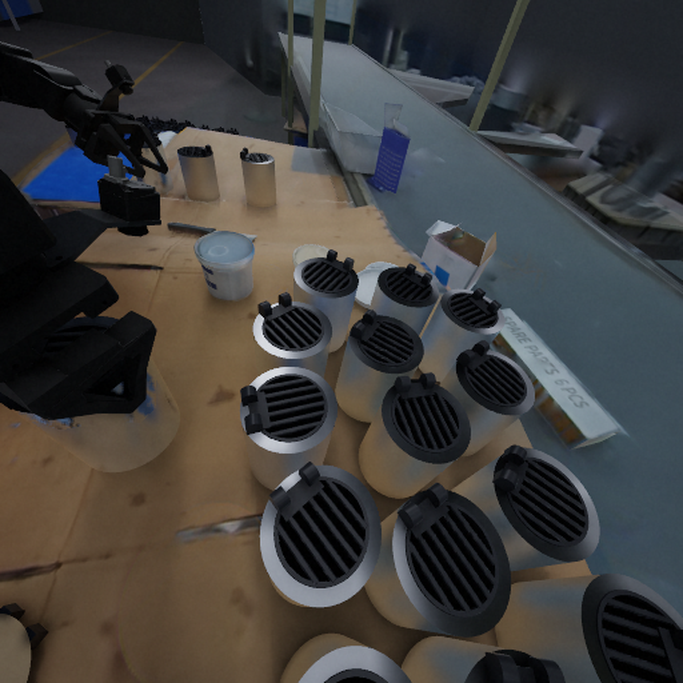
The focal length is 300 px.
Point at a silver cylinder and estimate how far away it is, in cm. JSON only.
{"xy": [335, 515], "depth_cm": 21.4}
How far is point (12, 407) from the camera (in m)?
0.182
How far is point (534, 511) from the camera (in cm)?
23.8
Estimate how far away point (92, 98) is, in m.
0.503
